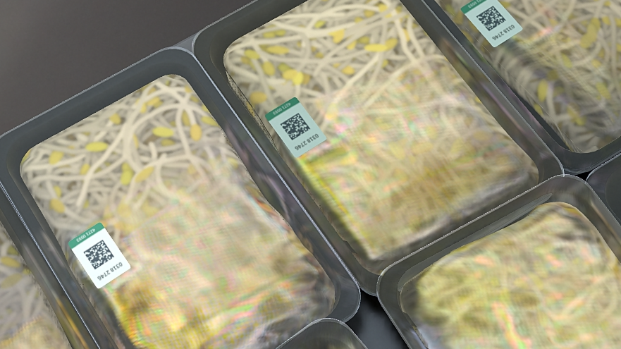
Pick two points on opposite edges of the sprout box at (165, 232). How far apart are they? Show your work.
Physical size ~ 12.2 cm
Endpoints: (66, 292), (274, 168)
Size in pixels = sqrt((274 - 66)**2 + (292 - 168)**2) = 242 px
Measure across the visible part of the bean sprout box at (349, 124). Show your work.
Physical size ~ 12.2 cm
Endpoints: (279, 175), (461, 45)
Size in pixels = sqrt((461 - 279)**2 + (175 - 45)**2) = 224 px
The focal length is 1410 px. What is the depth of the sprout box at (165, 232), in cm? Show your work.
Distance = focal length * physical size / size in pixels = 1410 * 12.2 / 242 = 71.1 cm
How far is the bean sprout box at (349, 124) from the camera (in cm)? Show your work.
Distance = focal length * physical size / size in pixels = 1410 * 12.2 / 224 = 76.8 cm
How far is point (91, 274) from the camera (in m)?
0.692
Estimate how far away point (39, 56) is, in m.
1.772
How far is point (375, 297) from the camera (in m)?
0.733
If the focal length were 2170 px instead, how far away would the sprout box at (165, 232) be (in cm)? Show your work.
Distance = focal length * physical size / size in pixels = 2170 * 12.2 / 242 = 109.4 cm
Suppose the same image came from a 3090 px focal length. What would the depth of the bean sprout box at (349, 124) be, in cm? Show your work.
Distance = focal length * physical size / size in pixels = 3090 * 12.2 / 224 = 168.3 cm
